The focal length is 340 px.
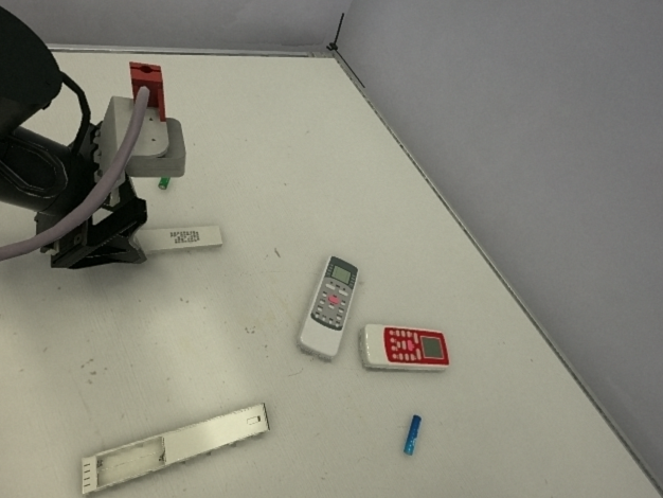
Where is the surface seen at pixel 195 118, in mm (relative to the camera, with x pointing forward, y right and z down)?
(518, -207, -198)

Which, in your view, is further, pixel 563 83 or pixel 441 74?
pixel 441 74

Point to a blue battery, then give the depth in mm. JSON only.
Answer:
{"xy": [412, 436], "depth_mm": 394}

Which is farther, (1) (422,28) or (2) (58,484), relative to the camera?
(1) (422,28)

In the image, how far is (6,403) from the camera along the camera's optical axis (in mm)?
285

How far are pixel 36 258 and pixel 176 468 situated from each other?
0.818 feet

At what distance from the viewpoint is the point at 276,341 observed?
39.7 centimetres

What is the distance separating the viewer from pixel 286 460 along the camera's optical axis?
0.34 metres

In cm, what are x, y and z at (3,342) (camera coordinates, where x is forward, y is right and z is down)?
(30.3, -29.1, 8.3)

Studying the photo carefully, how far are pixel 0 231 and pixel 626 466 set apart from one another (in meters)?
0.87

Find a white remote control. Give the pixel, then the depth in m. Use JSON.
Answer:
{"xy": [408, 349], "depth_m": 0.436}

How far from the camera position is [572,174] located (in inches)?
19.93

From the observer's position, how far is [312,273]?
46.2 cm

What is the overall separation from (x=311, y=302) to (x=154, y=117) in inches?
10.16

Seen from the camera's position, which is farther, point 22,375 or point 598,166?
point 598,166

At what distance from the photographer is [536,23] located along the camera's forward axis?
19.15 inches

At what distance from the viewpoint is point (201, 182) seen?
465 millimetres

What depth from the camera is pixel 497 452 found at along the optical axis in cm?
43.5

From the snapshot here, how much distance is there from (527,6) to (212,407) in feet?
2.18
